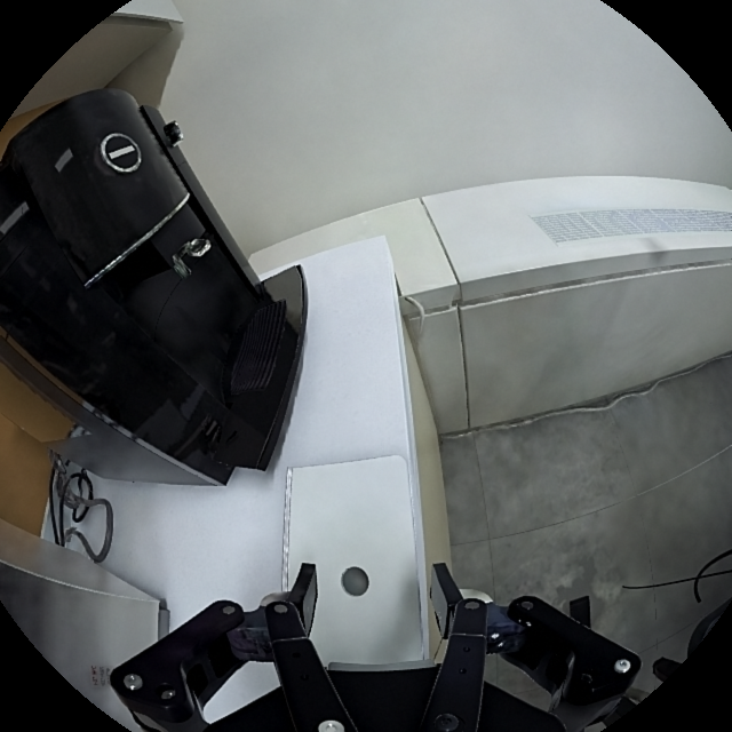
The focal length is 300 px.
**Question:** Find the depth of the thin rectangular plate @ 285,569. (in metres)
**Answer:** The distance from the camera to the thin rectangular plate @ 285,569 is 0.173 m.

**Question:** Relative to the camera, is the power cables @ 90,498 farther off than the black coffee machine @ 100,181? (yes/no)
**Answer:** Yes

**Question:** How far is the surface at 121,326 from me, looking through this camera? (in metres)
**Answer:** The surface at 121,326 is at a depth of 0.155 m.

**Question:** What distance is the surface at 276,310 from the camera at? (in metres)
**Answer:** The distance between the lens and the surface at 276,310 is 0.328 m.

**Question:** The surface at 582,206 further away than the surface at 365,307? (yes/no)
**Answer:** Yes

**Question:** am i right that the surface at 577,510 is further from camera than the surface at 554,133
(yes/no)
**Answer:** Yes

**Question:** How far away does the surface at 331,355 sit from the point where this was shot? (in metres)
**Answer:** The scene depth at the surface at 331,355 is 0.320 m.

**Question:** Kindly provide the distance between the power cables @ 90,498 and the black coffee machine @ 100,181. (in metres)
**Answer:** A straight line from the power cables @ 90,498 to the black coffee machine @ 100,181 would be 0.473 m long.

